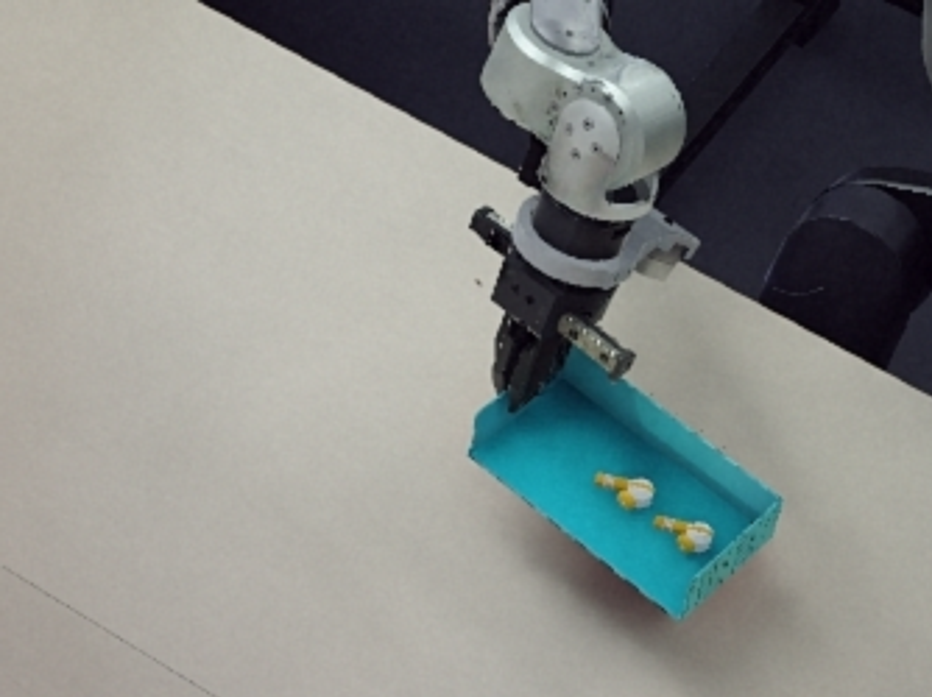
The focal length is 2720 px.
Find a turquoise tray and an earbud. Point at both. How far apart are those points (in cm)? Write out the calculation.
Turquoise tray: pixel (579, 425), depth ≈ 143.2 cm
Earbud: pixel (693, 539), depth ≈ 138.2 cm
Gap across the image ≈ 8.4 cm
Depth gap = 143.2 − 138.2 = 5.0 cm
Distance = √(gap across the image² + depth gap²) = √(8.4² + 5.0²) = 9.8 cm
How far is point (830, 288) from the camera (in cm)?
176.5
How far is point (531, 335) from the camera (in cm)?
138.9
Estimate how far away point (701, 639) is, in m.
1.438
